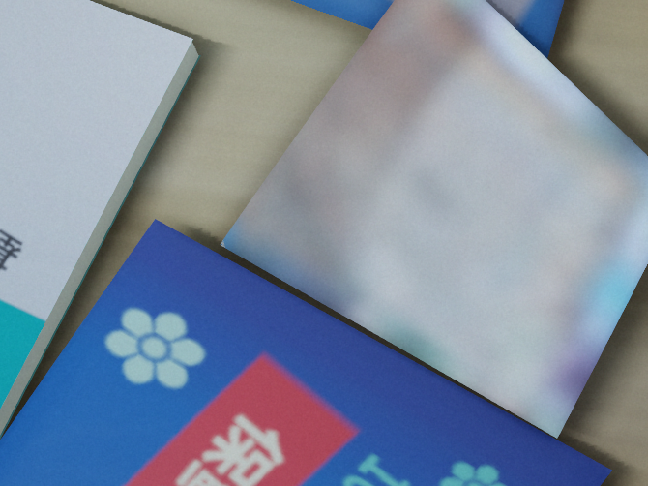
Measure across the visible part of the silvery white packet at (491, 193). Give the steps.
Actual span ≈ 15.6 cm
Endpoints: (324, 97), (639, 278)
Span in pixels = √((639 − 324)² + (278 − 97)²) = 363 px
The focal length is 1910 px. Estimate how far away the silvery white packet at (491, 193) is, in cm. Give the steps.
Distance = focal length × actual span / span in pixels = 1910 × 15.6 / 363 = 82.1 cm
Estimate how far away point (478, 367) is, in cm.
79.3
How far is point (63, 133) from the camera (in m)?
0.839
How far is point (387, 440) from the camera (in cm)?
78.4
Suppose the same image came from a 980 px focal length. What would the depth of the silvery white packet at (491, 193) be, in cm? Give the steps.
Distance = focal length × actual span / span in pixels = 980 × 15.6 / 363 = 42.1 cm
